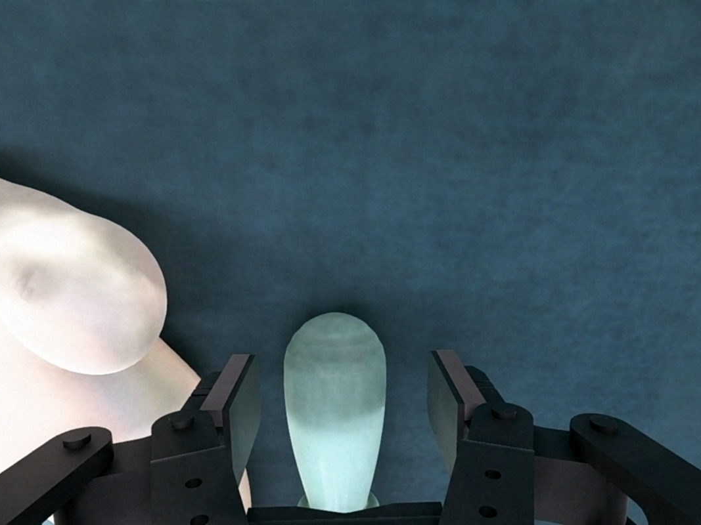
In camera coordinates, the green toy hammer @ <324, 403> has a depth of 14.7 cm.
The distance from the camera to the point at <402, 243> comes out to 16.2 cm.
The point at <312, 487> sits 15.7 cm from the camera.
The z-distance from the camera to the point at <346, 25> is 13.8 cm.
